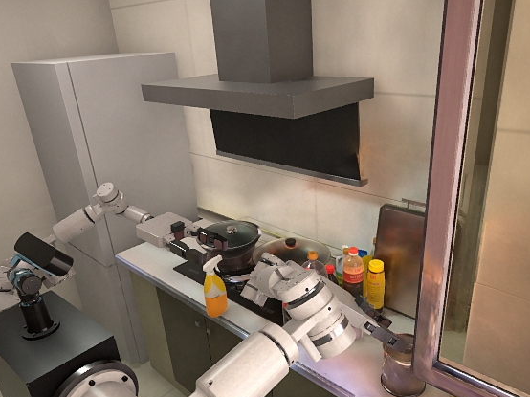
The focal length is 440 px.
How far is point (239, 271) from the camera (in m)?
2.062
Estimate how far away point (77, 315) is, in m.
0.931
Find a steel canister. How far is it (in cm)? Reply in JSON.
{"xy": [396, 376], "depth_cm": 130.2}
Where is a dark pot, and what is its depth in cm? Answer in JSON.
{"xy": [228, 254], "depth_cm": 200.4}
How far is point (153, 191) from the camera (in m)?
2.456
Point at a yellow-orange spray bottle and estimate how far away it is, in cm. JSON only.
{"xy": [218, 301], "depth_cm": 172.9}
